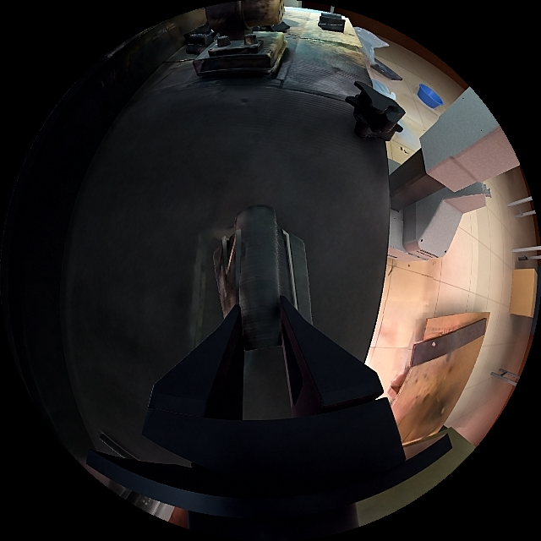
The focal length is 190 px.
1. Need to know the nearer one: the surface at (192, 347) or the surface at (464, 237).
The surface at (192, 347) is closer.
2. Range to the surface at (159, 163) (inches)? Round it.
Roughly 9 in.
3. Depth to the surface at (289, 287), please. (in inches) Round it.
About 5 in.
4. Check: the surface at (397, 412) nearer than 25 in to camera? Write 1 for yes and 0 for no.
0
